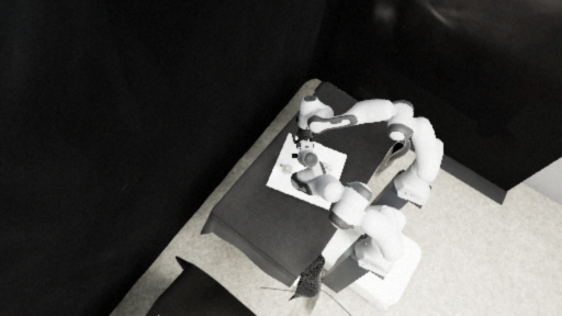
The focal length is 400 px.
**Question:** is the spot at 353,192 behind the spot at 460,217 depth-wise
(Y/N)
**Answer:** N

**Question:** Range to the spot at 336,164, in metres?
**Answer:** 2.40 metres

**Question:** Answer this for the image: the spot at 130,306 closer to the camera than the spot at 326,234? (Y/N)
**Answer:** N

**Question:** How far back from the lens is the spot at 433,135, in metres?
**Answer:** 1.93 metres

